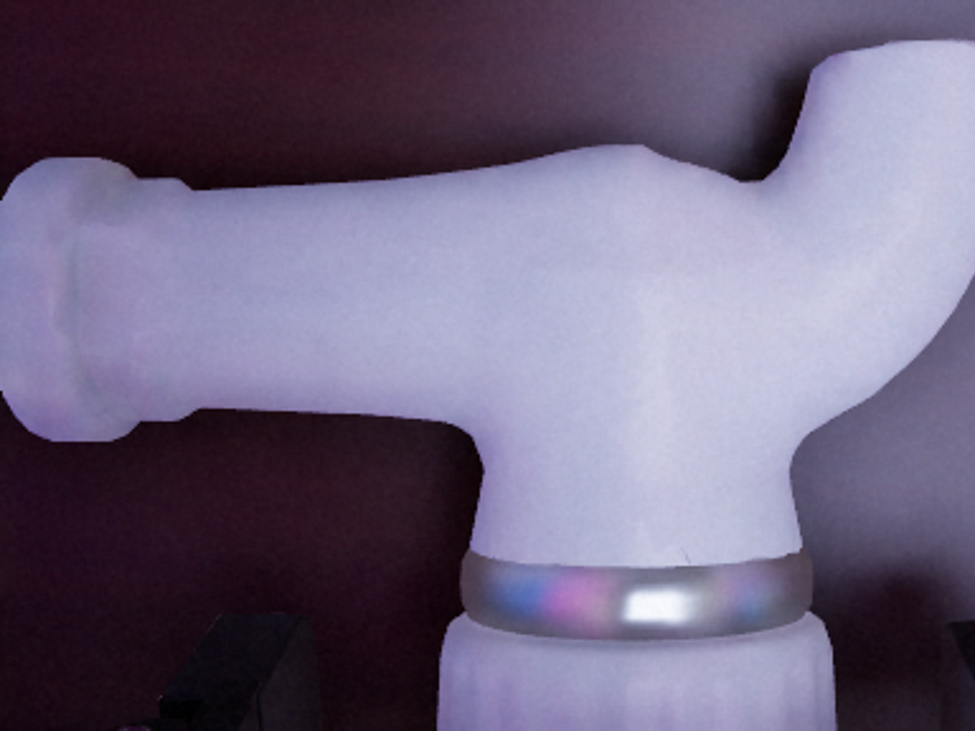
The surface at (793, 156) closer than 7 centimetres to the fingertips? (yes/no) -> yes
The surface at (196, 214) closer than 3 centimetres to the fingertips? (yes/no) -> no
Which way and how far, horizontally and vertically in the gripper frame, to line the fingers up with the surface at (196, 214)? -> left 4.0 centimetres, up 4.6 centimetres
